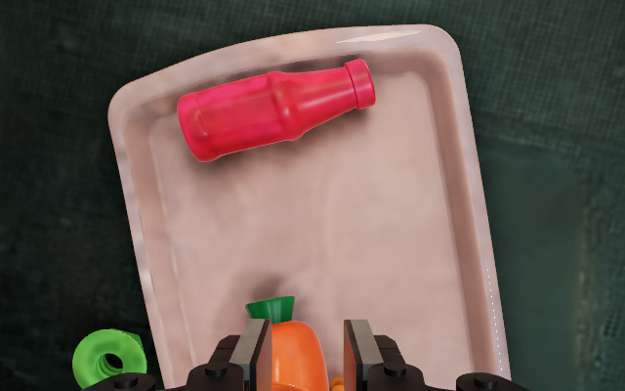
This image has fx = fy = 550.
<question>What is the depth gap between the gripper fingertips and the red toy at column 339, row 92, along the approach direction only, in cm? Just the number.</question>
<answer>6.5</answer>
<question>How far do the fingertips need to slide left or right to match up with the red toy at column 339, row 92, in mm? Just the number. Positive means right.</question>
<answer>+12</answer>
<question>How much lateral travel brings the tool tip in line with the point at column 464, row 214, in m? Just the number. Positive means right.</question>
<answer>+0.067</answer>
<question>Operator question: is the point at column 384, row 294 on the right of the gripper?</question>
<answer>yes</answer>
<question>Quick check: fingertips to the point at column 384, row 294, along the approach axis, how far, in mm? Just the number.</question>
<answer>89</answer>
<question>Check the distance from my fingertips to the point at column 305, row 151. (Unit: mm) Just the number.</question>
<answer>107</answer>
